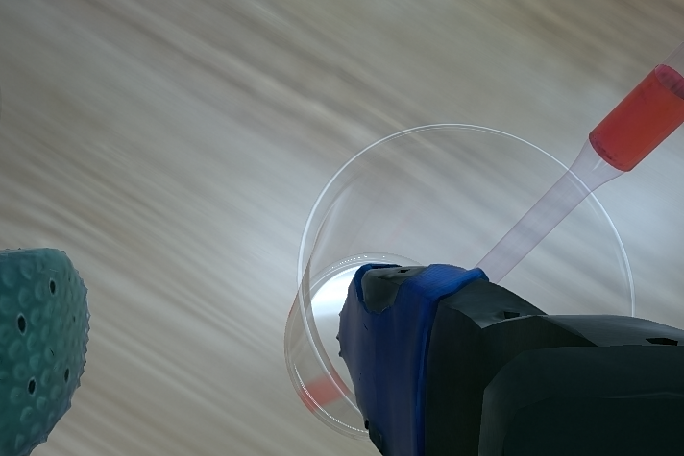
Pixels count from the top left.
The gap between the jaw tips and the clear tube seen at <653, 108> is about 9.4 centimetres.
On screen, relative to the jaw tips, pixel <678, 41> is higher.
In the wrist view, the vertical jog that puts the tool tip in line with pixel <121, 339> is 6.5 centimetres down.
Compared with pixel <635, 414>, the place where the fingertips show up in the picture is higher.
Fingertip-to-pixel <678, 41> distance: 26.4 centimetres.
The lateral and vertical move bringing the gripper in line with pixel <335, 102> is 2.3 centimetres to the right and 0.2 centimetres up.
